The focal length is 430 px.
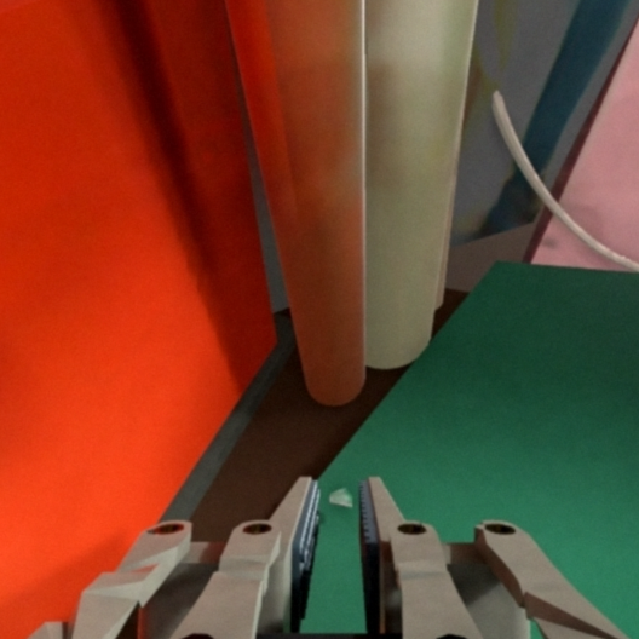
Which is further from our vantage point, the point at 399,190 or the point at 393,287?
the point at 393,287

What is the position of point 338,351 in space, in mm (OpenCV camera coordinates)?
(10, 16, 221)

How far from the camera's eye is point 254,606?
6.1 cm

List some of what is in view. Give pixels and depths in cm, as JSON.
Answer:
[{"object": "white cord", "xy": [518, 151], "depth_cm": 27.2}, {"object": "long orange cylinder", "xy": [281, 56], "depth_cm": 11.5}]

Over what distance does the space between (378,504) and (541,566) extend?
0.182 ft

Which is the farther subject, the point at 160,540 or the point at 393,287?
the point at 393,287

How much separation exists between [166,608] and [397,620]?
45 mm

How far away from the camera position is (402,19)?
5.19 inches

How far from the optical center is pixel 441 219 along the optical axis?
20.2cm

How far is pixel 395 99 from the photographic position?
0.150 meters

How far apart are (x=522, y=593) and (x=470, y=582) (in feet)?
0.064

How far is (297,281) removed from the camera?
0.185m

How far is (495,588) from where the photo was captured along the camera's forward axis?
8.1 cm

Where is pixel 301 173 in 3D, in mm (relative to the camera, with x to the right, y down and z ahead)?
(-5, -48, 142)

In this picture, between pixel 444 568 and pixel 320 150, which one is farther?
pixel 320 150

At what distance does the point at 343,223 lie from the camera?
0.161 meters

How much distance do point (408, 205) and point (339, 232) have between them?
40mm

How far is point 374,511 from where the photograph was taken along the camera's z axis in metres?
0.115
